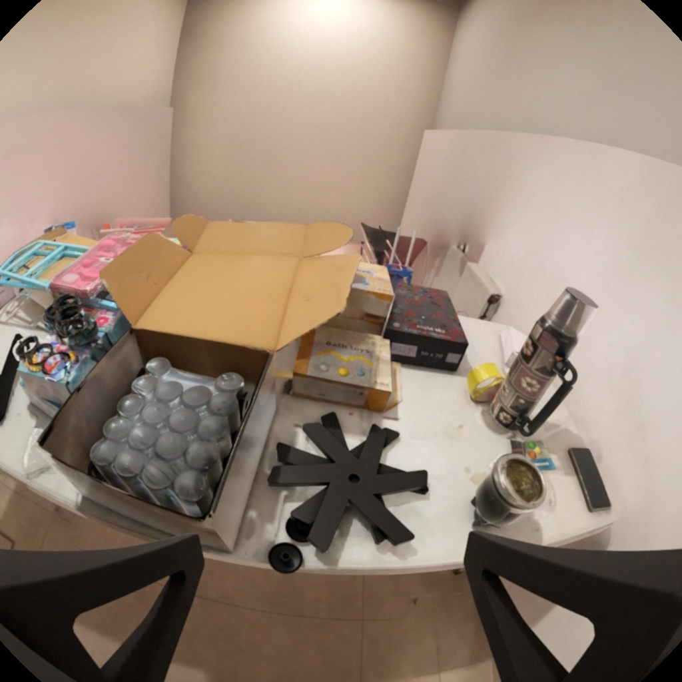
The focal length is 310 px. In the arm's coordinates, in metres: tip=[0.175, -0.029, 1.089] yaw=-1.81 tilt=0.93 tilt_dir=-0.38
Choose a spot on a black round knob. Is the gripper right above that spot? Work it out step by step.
Black round knob: pixel (280, 555)
Where the gripper would land: (282, 620)
Offset right in the picture ≈ -0.018 m
Offset up in the picture ≈ 0.073 m
Picture right, in the arm's axes = (cos(yaw), sin(yaw)) = (cos(-1.81), sin(-1.81)) = (-0.237, -0.972)
Picture up, in the arm's axes = (-sin(yaw), cos(yaw)) = (0.972, -0.237)
Move = offset right * picture right + offset up * picture up = -0.018 * (-0.237, -0.972) + 0.073 * (0.972, -0.237) = (0.075, 0.000) m
Goal = tip + move = (0.175, -0.029) + (0.075, 0.000) = (0.250, -0.029) m
Distance to move = sqrt(0.075^2 + 0.000^2) = 0.075 m
Lined up (within 0.02 m)? 0.075 >= 0.02, so no
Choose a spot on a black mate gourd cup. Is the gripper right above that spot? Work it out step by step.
Black mate gourd cup: pixel (517, 473)
Where the gripper would land: (282, 620)
Offset right in the picture ≈ 0.321 m
Offset up in the picture ≈ 0.167 m
Picture right, in the arm's axes = (cos(yaw), sin(yaw)) = (cos(-1.81), sin(-1.81)) = (-0.237, -0.972)
Picture up, in the arm's axes = (-sin(yaw), cos(yaw)) = (0.972, -0.237)
Move = offset right * picture right + offset up * picture up = 0.321 * (-0.237, -0.972) + 0.167 * (0.972, -0.237) = (0.086, -0.352) m
Goal = tip + move = (0.175, -0.029) + (0.086, -0.352) = (0.261, -0.381) m
Distance to move = sqrt(0.086^2 + (-0.352)^2) = 0.362 m
Lined up (within 0.02 m)? 0.362 >= 0.02, so no
